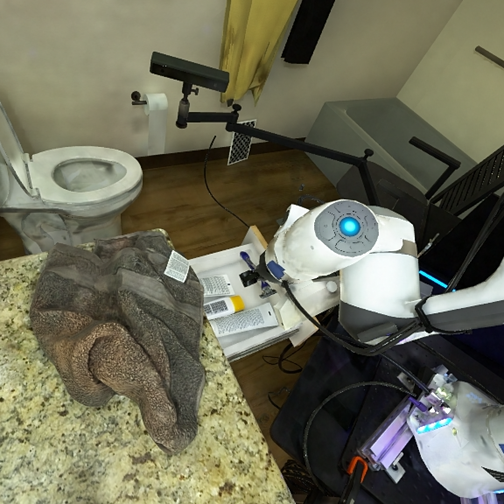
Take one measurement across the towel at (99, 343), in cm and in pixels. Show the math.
Physical size ≈ 26.1 cm
Endpoints: (39, 344), (199, 342)
Apparent size = √((199 − 39)² + (344 − 342)²) = 160 px
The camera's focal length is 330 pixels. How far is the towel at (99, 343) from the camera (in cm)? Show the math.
Distance = focal length × physical size ÷ apparent size = 330 × 26.1 ÷ 160 = 53.8 cm
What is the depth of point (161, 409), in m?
0.450
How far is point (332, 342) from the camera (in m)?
0.795
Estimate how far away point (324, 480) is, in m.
0.617
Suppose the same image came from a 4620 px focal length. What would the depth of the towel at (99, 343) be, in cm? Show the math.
Distance = focal length × physical size ÷ apparent size = 4620 × 26.1 ÷ 160 = 753.6 cm
